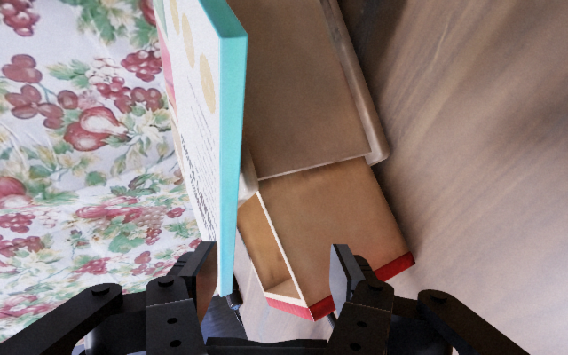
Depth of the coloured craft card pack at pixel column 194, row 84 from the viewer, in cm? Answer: About 21 centimeters.
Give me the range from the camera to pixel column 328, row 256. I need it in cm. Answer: About 23 centimeters.
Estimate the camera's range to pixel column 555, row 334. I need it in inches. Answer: About 7 inches.
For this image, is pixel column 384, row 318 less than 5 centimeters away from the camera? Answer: No.
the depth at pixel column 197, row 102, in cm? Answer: About 22 centimeters.
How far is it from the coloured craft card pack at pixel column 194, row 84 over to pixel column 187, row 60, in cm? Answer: About 2 centimeters.
